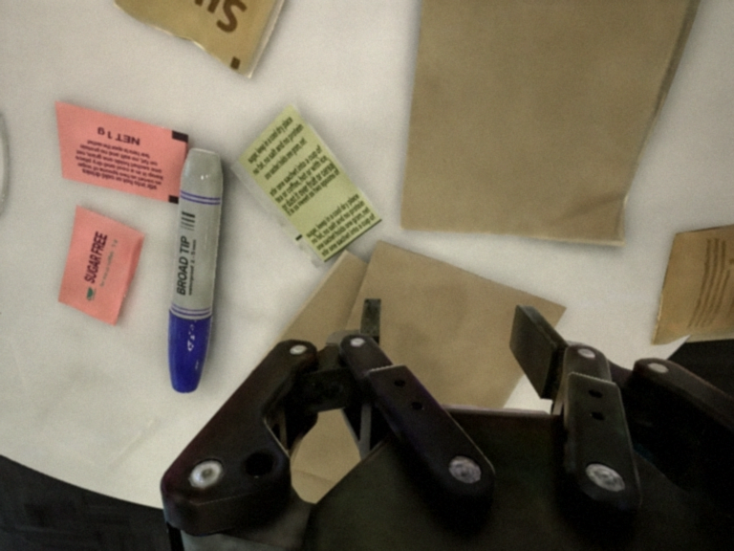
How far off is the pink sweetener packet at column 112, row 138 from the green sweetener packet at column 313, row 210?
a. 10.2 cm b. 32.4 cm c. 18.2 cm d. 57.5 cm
a.
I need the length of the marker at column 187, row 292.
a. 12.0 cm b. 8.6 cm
b.
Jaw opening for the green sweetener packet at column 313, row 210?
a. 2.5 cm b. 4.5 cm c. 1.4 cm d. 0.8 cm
b.
